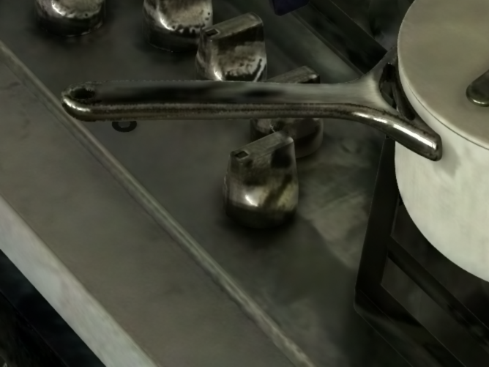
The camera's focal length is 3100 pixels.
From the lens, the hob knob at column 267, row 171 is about 1.8 m away.
